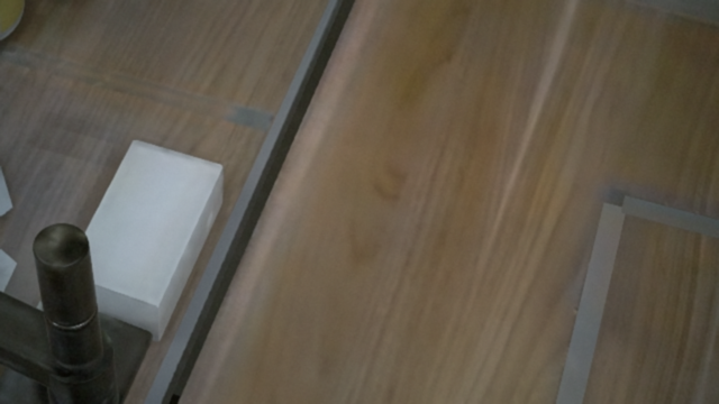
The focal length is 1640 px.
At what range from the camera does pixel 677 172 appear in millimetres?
1302

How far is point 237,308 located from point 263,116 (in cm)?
22.6

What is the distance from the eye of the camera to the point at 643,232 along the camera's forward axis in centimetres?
126.0

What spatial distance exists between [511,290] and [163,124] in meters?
0.328

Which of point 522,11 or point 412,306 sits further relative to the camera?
point 522,11

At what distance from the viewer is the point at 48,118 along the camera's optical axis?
4.381 ft

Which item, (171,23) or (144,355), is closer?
(144,355)

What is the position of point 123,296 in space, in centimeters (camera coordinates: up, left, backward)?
(-6.8, 17.0, -117.8)

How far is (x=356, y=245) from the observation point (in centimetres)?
123.0

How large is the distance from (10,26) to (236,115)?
20.8 centimetres

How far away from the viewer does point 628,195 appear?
1282 millimetres

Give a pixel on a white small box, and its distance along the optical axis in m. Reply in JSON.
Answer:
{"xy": [160, 228], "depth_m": 1.216}

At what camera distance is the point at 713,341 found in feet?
3.936

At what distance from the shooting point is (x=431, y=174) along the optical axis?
1280 mm

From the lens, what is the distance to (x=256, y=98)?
4.487 feet

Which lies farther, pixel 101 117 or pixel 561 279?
pixel 101 117

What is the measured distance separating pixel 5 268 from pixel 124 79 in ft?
0.709

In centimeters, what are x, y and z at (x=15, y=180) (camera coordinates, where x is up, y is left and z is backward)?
(1.7, 27.2, -129.2)
